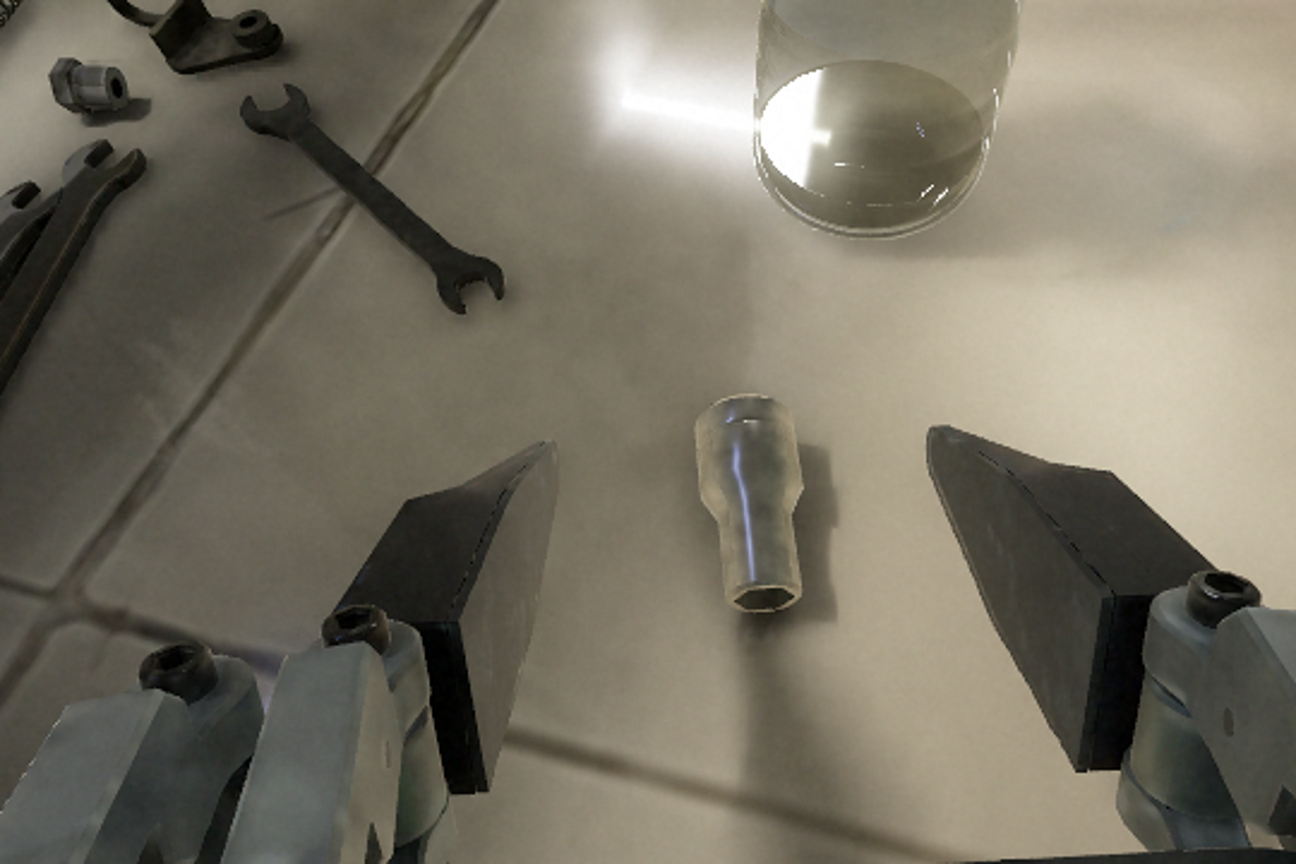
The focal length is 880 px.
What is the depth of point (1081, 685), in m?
0.09
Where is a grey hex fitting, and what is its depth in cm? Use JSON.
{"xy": [104, 85], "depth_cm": 26.4}
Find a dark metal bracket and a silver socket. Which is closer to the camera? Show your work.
Dark metal bracket: pixel (222, 37), depth ≈ 28.6 cm
Silver socket: pixel (757, 553), depth ≈ 16.5 cm
Compare the depths: 16.5 < 28.6
Closer: silver socket
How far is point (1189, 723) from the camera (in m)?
0.07
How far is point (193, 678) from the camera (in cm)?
6.8
